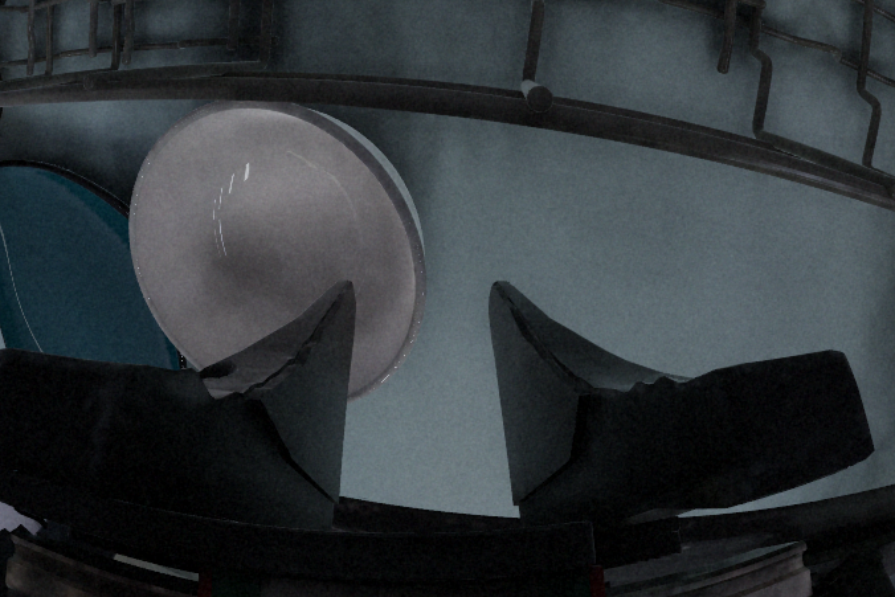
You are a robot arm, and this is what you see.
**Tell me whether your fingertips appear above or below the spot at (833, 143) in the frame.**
Below.

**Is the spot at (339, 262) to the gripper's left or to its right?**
Left.

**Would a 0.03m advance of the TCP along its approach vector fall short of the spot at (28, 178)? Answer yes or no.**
Yes.

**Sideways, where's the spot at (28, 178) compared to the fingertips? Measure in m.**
0.221m left.

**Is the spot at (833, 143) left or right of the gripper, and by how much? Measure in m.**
0.173m right.

